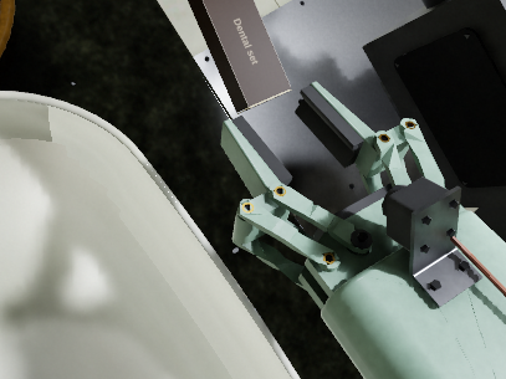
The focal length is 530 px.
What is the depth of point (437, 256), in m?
0.240
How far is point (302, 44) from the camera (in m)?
1.005
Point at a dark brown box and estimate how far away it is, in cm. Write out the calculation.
Pixel: (228, 26)
Opposite edges: (203, 36), (259, 12)
Size in the image = √((259 - 203)² + (36 - 12)²) = 61 px
Real size ≈ 3.6 cm
Distance = focal length × real size / size in the image = 530 × 3.6 / 61 = 31.3 cm
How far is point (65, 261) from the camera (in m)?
0.422
